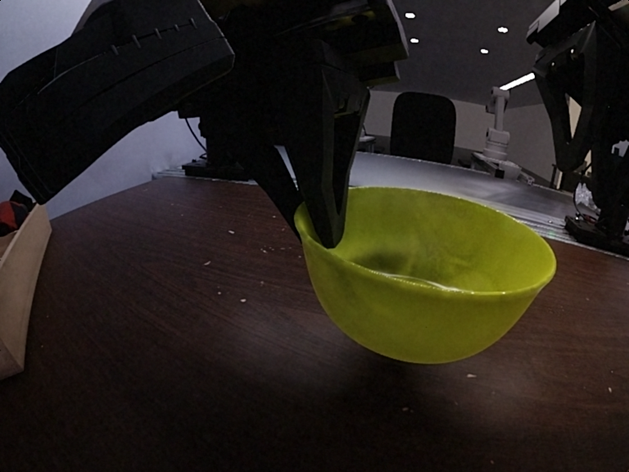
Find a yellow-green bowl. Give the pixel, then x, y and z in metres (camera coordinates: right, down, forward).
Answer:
(413, 263), at (0.059, 0.016, 0.154)

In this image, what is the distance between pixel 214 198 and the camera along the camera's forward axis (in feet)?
1.331

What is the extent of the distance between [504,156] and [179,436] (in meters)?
1.220

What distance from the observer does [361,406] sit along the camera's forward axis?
114 millimetres

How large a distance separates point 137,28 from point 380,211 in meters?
0.145

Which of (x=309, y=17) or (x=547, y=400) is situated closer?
(x=309, y=17)

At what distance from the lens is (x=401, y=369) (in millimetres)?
135

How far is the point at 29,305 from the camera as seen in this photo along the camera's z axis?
0.137 m

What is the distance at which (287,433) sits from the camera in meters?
0.100

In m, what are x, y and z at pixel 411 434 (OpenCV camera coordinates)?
(0.045, 0.093, 0.097)

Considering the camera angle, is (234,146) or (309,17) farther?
(234,146)

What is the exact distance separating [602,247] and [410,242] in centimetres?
44.7

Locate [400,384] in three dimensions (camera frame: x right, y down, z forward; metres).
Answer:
(0.046, 0.080, 0.125)

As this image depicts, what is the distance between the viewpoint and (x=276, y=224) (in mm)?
318

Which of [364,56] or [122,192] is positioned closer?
[364,56]

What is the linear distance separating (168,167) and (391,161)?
2.119 ft

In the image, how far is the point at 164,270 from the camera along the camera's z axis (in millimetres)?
216

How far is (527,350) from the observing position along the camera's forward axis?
134 mm
